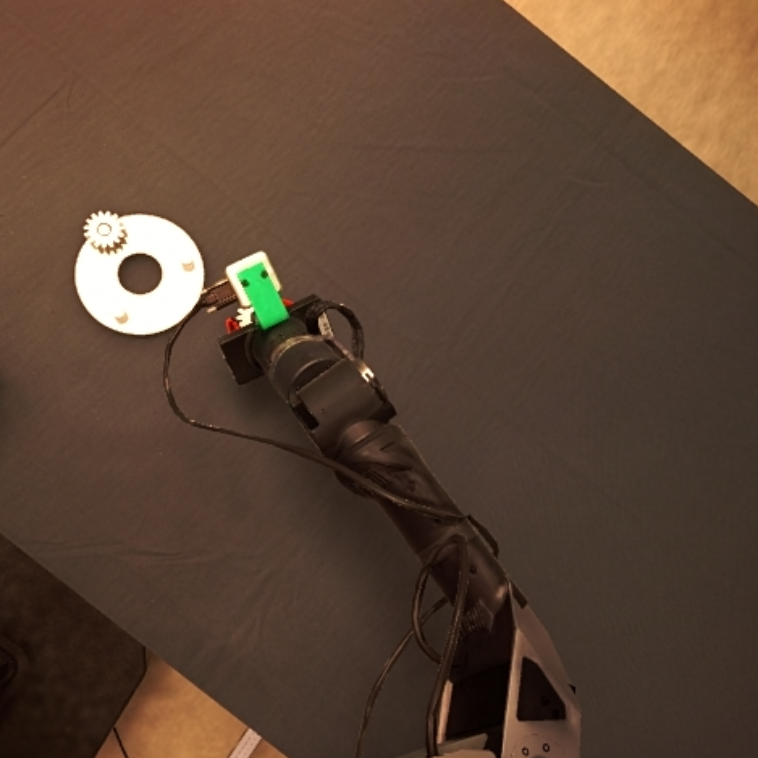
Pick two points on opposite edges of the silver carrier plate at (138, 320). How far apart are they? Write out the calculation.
Real size ~ 13.5 cm
Edge pixels: (96, 318), (182, 232)
Size in the image = sqrt((182 - 96)**2 + (318 - 232)**2) = 122 px
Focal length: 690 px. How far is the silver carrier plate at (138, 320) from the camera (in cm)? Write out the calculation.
Depth = focal length * real size / size in the image = 690 * 13.5 / 122 = 76.4 cm
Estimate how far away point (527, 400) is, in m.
0.83
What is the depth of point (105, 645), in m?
1.25
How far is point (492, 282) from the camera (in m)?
0.84
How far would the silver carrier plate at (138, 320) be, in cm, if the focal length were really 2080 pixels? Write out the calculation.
Depth = focal length * real size / size in the image = 2080 * 13.5 / 122 = 230.2 cm
